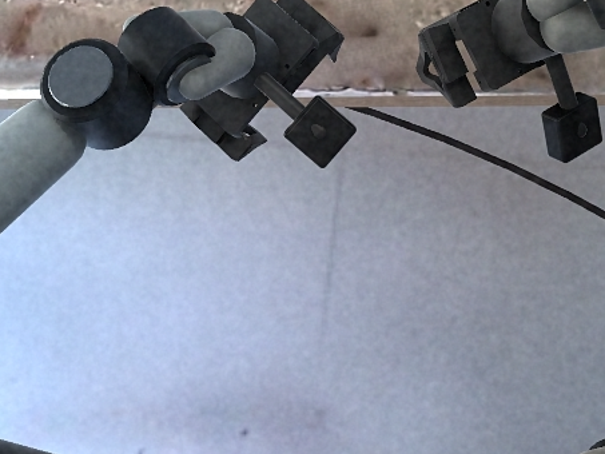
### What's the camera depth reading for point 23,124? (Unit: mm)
868

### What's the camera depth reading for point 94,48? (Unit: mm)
868

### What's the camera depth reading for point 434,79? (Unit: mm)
1012

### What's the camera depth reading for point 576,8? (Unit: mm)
893

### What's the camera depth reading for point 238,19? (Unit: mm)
962

